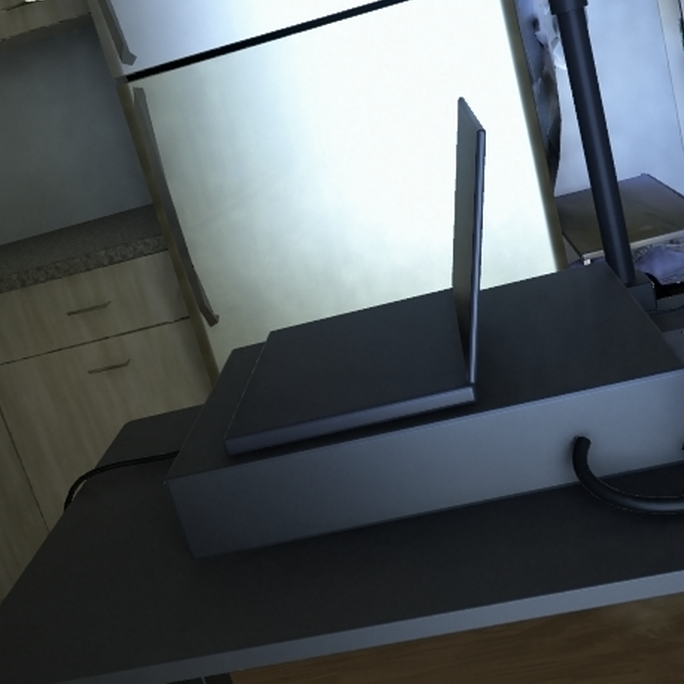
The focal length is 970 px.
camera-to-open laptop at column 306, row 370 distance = 103 centimetres
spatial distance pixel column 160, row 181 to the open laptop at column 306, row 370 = 85 centimetres
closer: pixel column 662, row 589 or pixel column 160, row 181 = Pixel column 662, row 589
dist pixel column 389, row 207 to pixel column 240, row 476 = 104 centimetres
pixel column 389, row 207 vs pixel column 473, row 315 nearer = Pixel column 473, row 315
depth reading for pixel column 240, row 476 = 89 centimetres
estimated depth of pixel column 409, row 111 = 178 centimetres
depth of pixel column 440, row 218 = 184 centimetres
